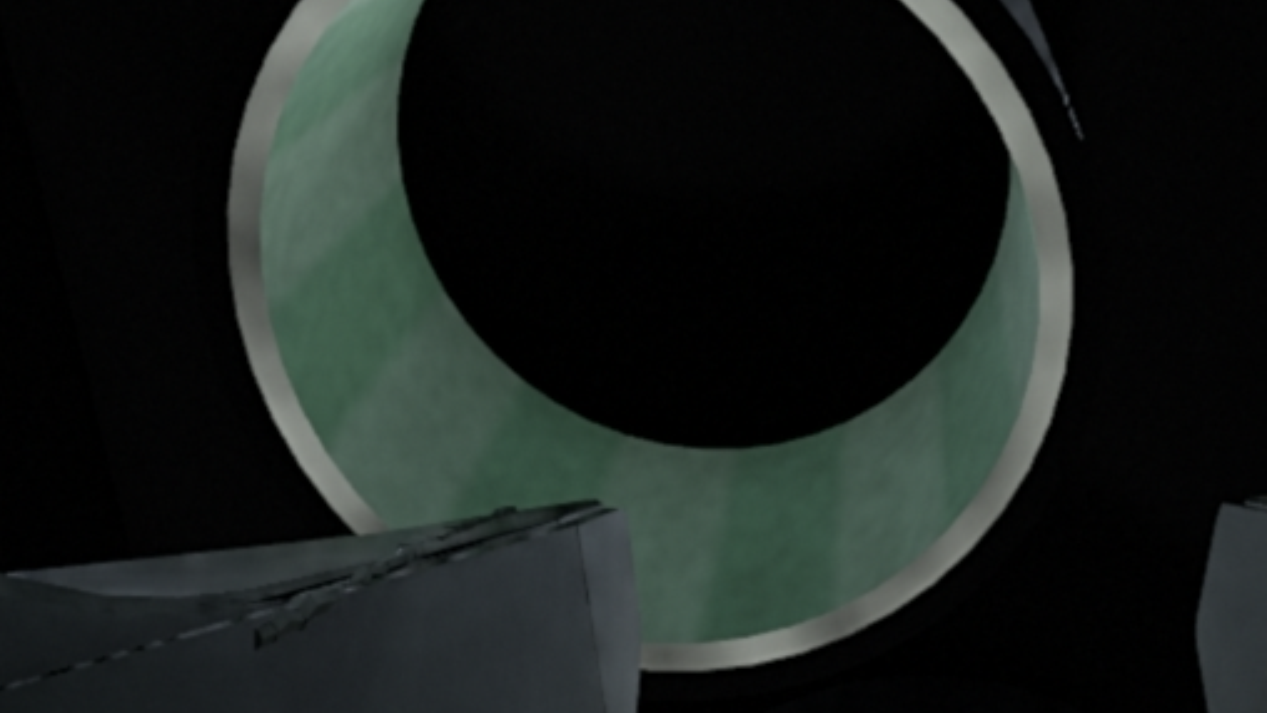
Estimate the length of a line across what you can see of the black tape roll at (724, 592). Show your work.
Physical size: about 8.5 cm
Opposite edges: (232, 408), (1064, 96)
Size in the image = sqrt((1064 - 232)^2 + (408 - 96)^2) = 889 px
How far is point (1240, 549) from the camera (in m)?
0.099
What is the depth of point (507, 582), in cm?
7.2
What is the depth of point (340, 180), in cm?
19.1
